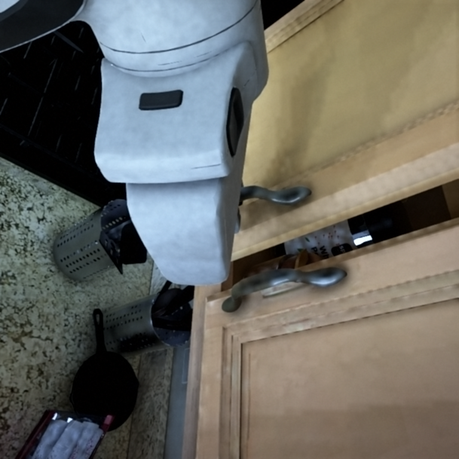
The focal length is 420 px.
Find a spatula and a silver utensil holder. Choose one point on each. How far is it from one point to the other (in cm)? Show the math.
Spatula: at (112, 244), depth ~ 72.0 cm
Silver utensil holder: at (91, 232), depth ~ 78.3 cm
Gap in the image plane ~ 6.1 cm
Depth gap = 78.3 - 72.0 = 6.3 cm
Total distance = sqrt(gap in the image plane**2 + depth gap**2) = sqrt(6.1**2 + 6.3**2) = 8.8 cm
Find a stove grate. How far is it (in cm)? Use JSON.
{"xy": [93, 71], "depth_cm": 106.4}
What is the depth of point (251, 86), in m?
0.22
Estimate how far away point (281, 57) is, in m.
0.50
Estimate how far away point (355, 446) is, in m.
0.27
